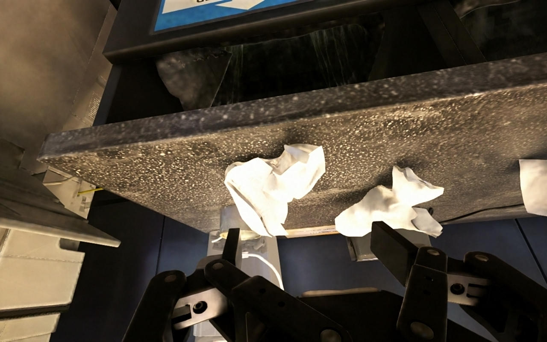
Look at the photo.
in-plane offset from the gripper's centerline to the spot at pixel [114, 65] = left: 245 millimeters, up: 157 millimeters
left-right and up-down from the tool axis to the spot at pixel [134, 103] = left: 222 millimeters, up: 101 millimeters
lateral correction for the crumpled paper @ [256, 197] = left
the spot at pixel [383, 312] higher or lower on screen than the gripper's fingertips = lower
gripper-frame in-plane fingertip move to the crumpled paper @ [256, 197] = left: 33 millimeters, down: 11 millimeters
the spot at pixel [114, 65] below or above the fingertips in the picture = above
